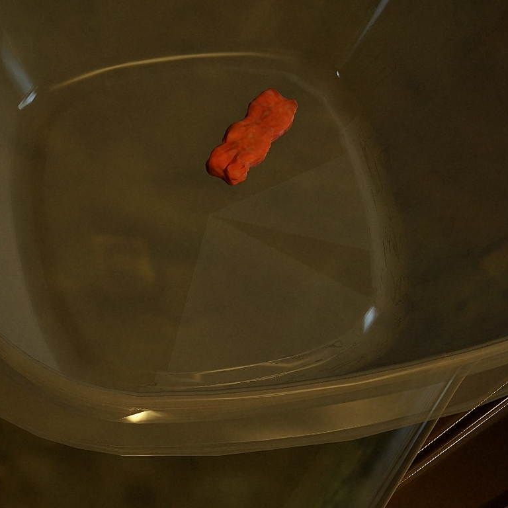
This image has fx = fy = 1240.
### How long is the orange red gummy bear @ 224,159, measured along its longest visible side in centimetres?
2.9

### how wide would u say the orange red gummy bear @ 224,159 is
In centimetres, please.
1.2

